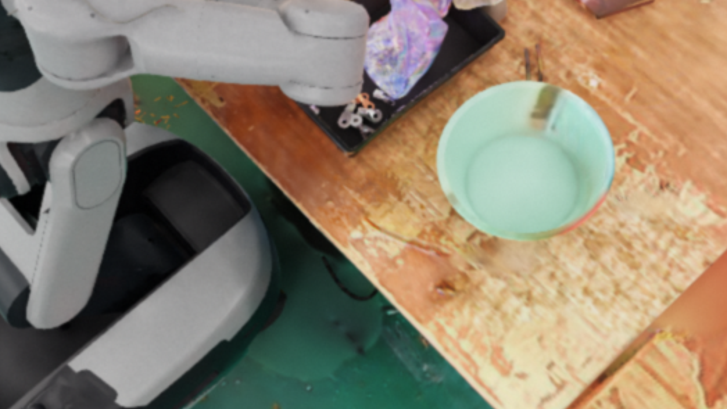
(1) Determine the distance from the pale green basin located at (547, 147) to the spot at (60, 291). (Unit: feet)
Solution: 3.0 feet.
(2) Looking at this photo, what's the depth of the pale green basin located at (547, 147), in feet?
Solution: 5.0 feet.
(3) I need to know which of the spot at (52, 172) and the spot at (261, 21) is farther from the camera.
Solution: The spot at (52, 172).
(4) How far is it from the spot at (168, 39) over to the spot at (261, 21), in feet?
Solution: 0.3 feet.
